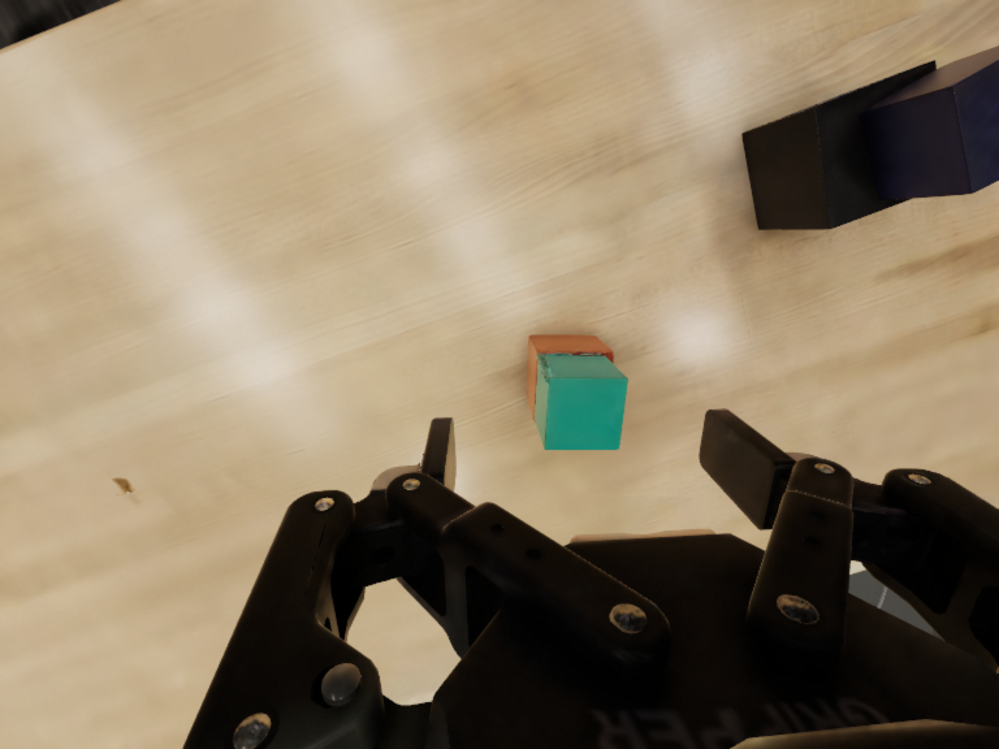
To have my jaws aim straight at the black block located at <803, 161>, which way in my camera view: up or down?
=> up
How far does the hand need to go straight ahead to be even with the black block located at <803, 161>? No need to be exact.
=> 13 cm
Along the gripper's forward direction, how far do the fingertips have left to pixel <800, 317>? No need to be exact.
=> 18 cm
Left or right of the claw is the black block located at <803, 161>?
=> right
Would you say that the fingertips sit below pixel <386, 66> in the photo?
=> yes
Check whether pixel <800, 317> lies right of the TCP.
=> yes
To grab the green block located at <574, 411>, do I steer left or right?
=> right
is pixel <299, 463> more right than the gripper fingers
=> no
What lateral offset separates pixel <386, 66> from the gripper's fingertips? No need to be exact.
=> 9 cm left
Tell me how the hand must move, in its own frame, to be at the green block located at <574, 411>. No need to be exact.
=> 2 cm right, 3 cm down and 8 cm forward
